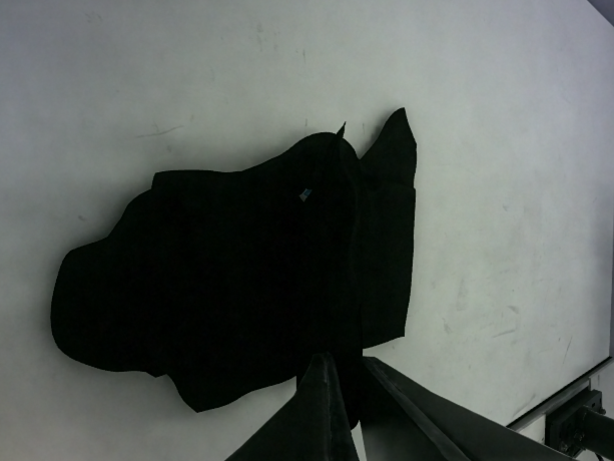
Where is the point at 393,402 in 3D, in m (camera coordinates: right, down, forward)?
(0.015, 0.030, 0.057)

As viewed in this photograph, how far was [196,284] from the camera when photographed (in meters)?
0.198

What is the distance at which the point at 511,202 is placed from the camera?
0.458 metres

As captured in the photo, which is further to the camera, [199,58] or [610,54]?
[610,54]

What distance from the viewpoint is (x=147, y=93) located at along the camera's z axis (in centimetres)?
20.6

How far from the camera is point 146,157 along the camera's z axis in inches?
8.14

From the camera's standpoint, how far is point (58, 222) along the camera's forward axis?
7.24 inches

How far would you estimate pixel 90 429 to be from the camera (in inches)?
7.68

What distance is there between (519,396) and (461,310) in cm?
22.0

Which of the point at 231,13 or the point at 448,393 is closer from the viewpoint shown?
the point at 231,13

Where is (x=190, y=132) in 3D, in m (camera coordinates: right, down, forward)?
(-0.080, -0.067, 0.221)

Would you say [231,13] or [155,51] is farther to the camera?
[231,13]

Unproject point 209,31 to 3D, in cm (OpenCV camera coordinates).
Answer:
(-6.8, -14.1, 22.5)

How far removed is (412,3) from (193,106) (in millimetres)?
270

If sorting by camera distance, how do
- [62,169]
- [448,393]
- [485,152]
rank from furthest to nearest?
[485,152], [448,393], [62,169]

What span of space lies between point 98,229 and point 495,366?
0.501 metres

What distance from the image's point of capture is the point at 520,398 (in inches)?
19.23

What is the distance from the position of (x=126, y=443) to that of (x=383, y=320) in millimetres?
217

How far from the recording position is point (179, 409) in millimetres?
222

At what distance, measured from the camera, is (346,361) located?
87 millimetres

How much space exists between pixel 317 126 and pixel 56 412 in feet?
0.863

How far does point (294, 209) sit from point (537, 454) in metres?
0.211

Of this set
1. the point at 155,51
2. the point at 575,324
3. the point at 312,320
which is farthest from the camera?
the point at 575,324
